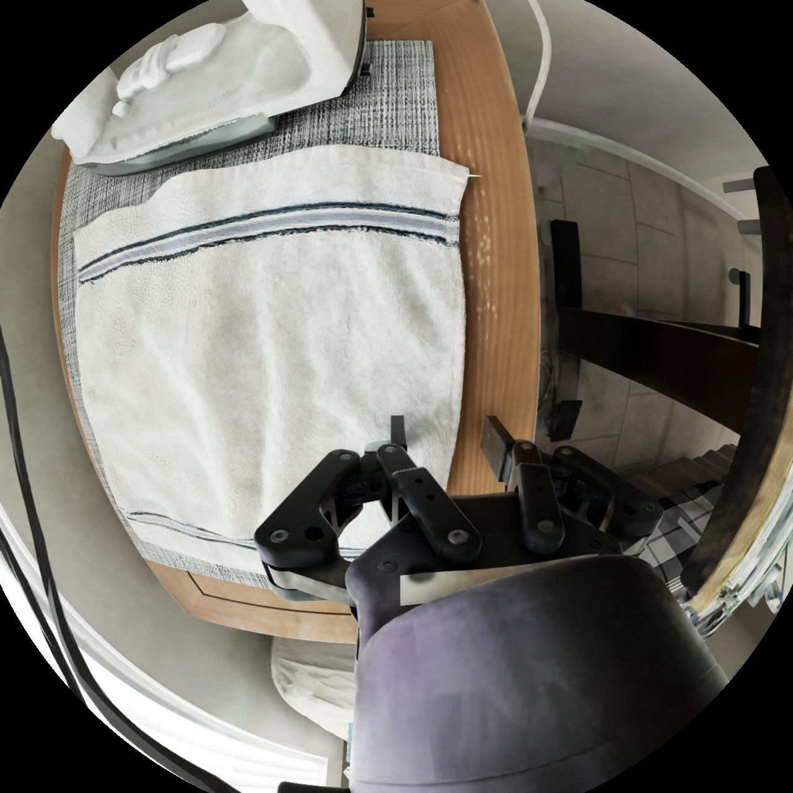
<question>Forward distance along the tool axis, fingertips to point column 247, row 156 (cm)? A rough figure will do.</question>
<answer>Approx. 1cm</answer>
<question>I need the distance between the fingertips and the white power cord at pixel column 525, row 126. Answer in cm. A rough figure will do.</question>
<answer>Approx. 21cm</answer>
<question>In order to align with point column 171, row 557, should the arm translate left or right?</question>
<answer>Left</answer>
<question>Point column 247, row 156: lateral and vertical shift needed to align the TCP (cm)? A rough figure will do.</question>
<answer>12cm to the left / 17cm up</answer>
